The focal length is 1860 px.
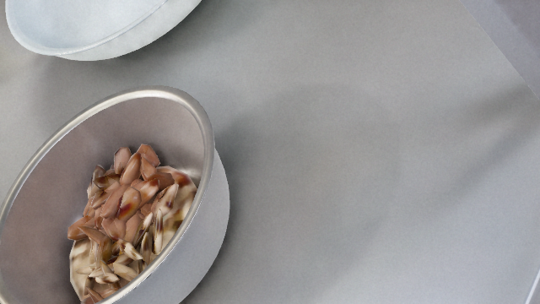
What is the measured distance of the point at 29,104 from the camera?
4.610ft

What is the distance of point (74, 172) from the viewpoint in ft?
4.125

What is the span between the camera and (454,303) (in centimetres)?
105.0

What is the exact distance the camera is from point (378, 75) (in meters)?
1.197

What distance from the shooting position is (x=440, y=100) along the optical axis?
3.777ft

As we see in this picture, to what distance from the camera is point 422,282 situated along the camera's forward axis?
42.25 inches

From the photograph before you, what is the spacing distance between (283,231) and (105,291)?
0.400 feet

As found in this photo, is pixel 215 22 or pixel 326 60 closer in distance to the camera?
pixel 326 60

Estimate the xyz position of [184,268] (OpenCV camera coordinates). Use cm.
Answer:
(-5.3, 7.2, 113.9)

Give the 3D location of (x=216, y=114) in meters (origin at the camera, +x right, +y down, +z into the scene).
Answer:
(-0.037, -0.026, 1.270)

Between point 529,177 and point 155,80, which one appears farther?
point 155,80

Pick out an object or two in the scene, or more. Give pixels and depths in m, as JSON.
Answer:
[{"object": "food slices", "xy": [99, 241], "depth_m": 1.204}]

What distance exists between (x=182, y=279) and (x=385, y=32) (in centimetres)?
21.7

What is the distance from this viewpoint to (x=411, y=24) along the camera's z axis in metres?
1.208

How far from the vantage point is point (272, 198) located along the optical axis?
3.898ft

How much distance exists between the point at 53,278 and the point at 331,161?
8.15 inches

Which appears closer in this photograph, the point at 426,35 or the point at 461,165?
the point at 461,165

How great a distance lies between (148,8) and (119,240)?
247mm
